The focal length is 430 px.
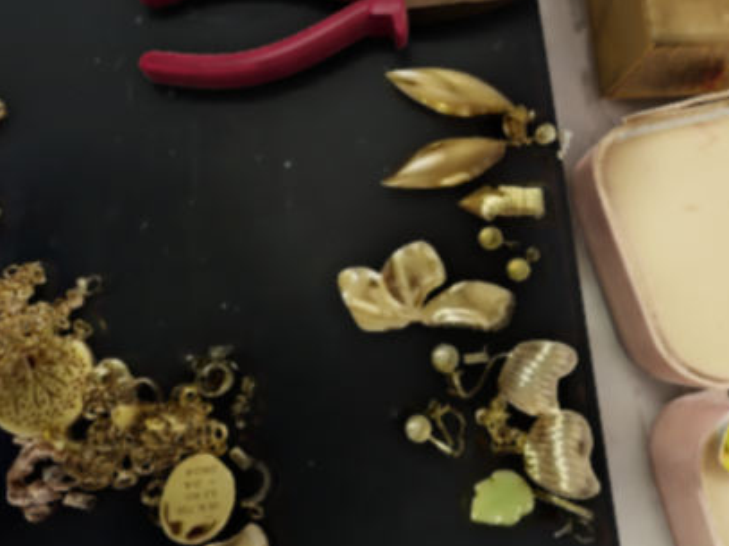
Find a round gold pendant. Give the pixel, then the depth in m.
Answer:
(25, 382), 0.149 m

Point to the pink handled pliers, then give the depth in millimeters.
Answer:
(378, 9), 146 millimeters

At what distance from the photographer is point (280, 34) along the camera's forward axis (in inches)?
6.40

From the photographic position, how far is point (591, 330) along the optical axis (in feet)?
0.56

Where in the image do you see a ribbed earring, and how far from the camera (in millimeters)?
(570, 473), 126 millimeters

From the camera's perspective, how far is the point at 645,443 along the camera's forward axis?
165 mm

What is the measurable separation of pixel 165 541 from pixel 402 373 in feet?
0.29

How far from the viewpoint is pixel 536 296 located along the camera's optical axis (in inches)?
5.68

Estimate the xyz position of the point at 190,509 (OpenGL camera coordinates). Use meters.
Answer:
(-0.049, -0.069, -0.136)

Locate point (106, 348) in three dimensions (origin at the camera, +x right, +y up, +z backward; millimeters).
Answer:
(-82, -24, -152)

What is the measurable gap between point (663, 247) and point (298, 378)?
0.473 feet

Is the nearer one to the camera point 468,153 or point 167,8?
point 468,153

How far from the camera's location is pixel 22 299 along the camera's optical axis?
15.0 centimetres

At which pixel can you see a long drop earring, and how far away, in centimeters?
[482, 154], 14.5 centimeters

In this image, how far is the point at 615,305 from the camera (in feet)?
0.53

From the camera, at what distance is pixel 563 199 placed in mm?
148

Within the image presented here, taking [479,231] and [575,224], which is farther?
[575,224]

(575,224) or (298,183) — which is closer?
(298,183)

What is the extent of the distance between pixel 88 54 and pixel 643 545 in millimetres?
283

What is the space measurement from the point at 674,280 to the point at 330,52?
0.15 meters

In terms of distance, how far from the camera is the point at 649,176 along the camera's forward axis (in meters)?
0.16
